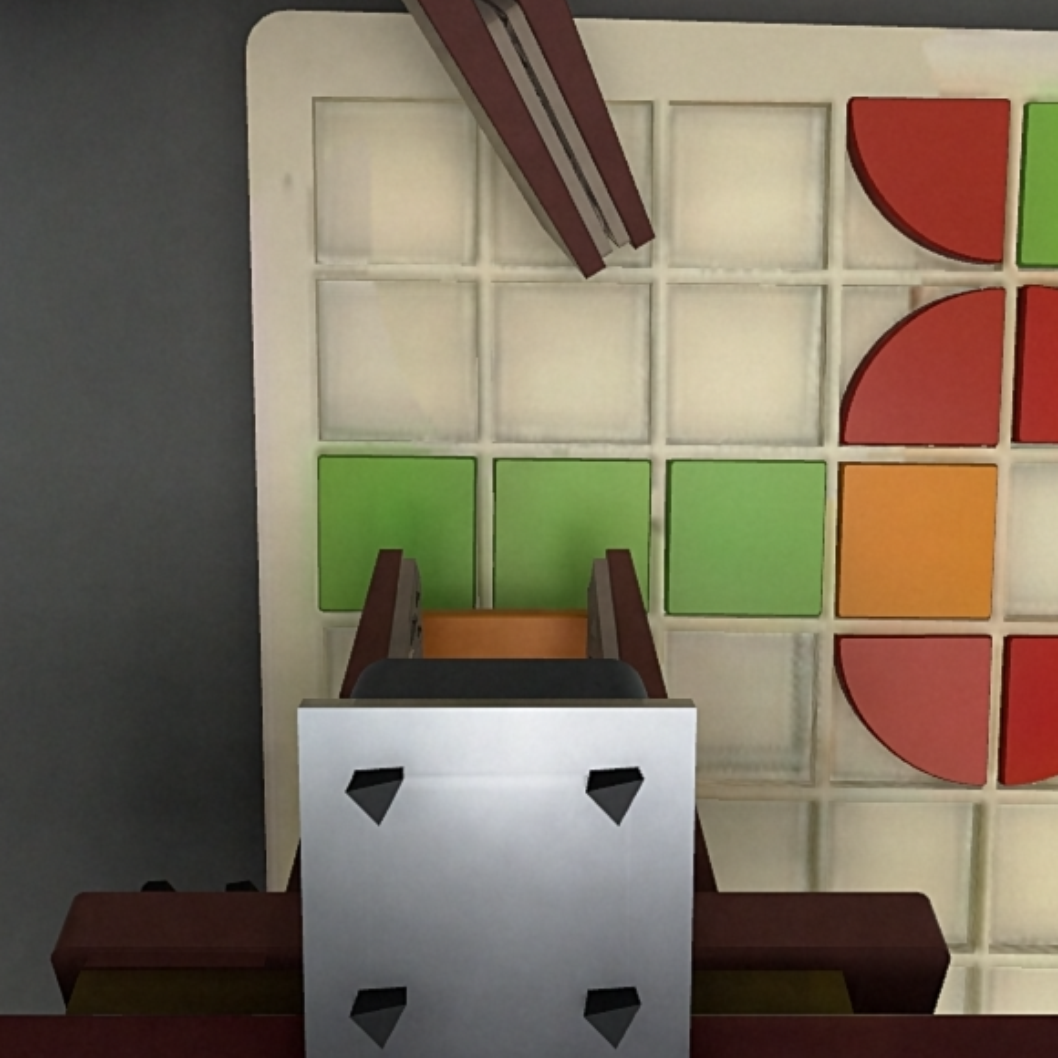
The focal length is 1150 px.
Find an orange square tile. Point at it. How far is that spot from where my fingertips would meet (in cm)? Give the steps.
Where the fingertips would meet: at (504, 615), depth ≈ 17.4 cm
Orange square tile: at (914, 520), depth ≈ 19.0 cm
Forward = object depth - fingertip depth = 19.0 - 17.4 = 1.6 cm
Right of the fingertips ≈ 6.8 cm
Down from the fingertips ≈ -1.4 cm
Straight-line distance = √(forward² + right² + down²) = √(1.6² + 6.8² + (-1.4)²) = 7.1 cm
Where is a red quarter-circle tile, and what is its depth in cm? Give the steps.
Position in the image: (943, 338)
Edges: (859, 364), (1003, 367)
Apparent span = √((1003 - 859)² + (367 - 364)²) = 144 px
Real span ≈ 2.3 cm
Depth = focal length · real span / apparent span = 1150 · 2.3 / 144 = 18.4 cm
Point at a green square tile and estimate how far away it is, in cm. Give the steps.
Position in the image: (750, 548)
Edges: (664, 536), (824, 538)
Apparent span = √((824 - 664)² + (538 - 536)²) = 160 px
Real span ≈ 2.6 cm
Depth = focal length · real span / apparent span = 1150 · 2.6 / 160 = 18.7 cm
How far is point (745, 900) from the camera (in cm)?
10.8
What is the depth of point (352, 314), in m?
0.191
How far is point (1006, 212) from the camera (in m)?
0.187
